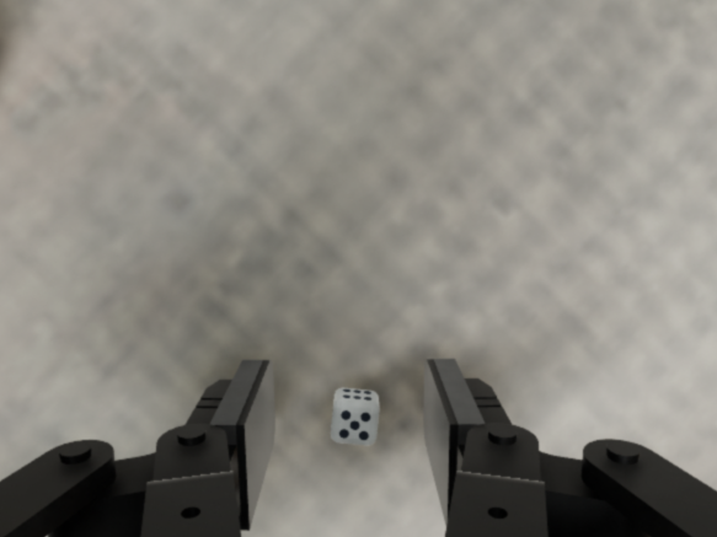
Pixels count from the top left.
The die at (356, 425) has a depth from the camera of 15.7 cm.
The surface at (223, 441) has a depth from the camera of 11.3 cm.
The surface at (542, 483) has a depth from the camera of 9.2 cm.
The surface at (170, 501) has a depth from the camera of 8.7 cm.
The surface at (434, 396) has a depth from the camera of 14.1 cm.
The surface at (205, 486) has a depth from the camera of 9.0 cm.
